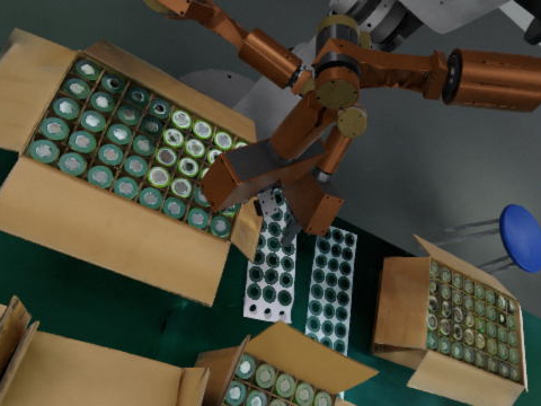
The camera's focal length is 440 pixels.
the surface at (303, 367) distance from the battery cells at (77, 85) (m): 0.517
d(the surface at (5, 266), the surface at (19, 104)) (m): 0.235
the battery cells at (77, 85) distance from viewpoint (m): 0.646
